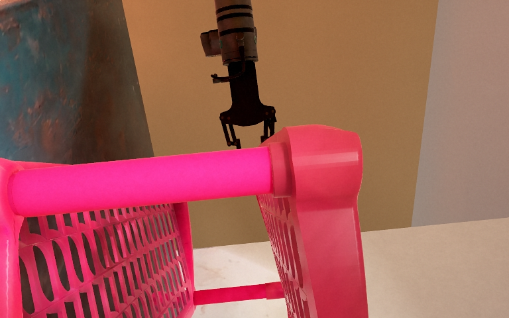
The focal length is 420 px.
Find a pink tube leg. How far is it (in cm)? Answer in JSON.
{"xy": [243, 295], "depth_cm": 76.1}
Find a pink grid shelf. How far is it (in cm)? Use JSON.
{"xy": [331, 252], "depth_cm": 20.9}
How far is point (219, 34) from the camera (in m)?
0.642
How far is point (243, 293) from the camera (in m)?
0.761
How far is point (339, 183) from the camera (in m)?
0.207
